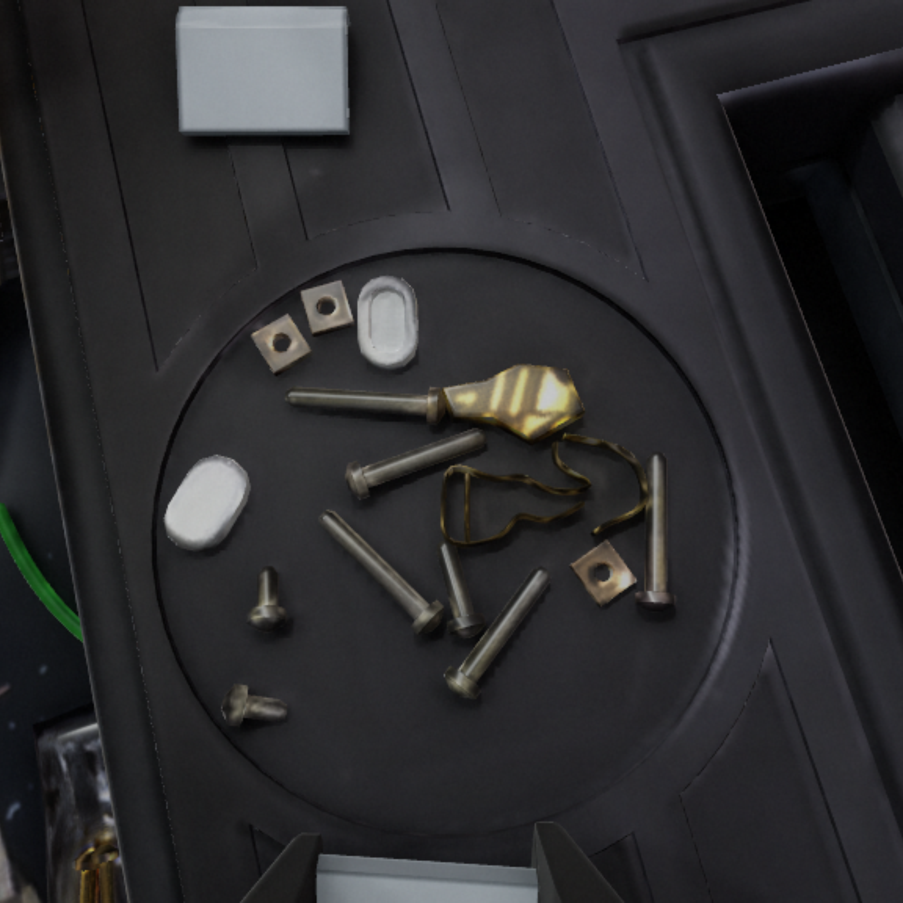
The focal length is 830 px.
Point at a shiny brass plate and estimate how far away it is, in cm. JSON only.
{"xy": [532, 409], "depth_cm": 12.7}
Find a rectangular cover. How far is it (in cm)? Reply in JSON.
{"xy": [223, 88], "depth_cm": 13.5}
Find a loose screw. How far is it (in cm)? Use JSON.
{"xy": [657, 538], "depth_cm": 12.3}
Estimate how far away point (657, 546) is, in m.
0.123
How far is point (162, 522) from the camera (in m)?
0.126
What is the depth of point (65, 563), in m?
0.184
